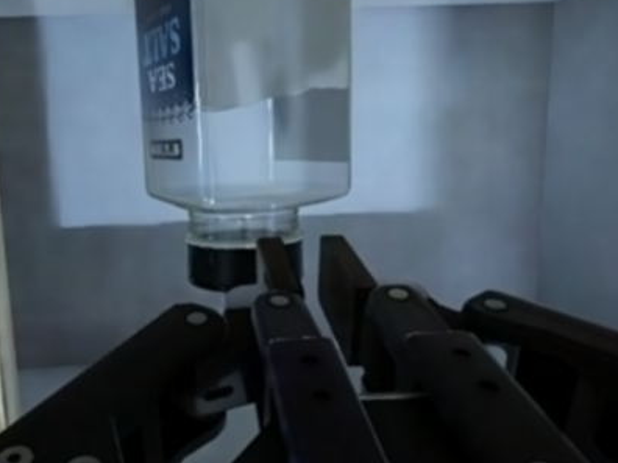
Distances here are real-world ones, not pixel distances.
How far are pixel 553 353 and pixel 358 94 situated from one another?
1.319ft

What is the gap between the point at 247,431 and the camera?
14.77 inches

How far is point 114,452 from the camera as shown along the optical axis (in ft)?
0.256

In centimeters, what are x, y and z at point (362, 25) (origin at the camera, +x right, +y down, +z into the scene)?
(4.0, -16.9, 48.5)

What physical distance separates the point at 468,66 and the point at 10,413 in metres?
0.452

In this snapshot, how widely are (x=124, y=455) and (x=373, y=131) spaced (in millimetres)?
429

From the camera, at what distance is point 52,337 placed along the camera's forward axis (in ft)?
1.513

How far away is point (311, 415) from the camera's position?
0.082 m

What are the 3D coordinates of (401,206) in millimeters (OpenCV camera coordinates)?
(76, -21, 519)

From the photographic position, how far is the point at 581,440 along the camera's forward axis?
116mm

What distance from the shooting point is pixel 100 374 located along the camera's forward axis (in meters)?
0.093

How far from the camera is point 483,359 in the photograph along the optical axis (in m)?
0.098

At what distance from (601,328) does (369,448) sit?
0.063 m

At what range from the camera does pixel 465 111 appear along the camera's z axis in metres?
0.519
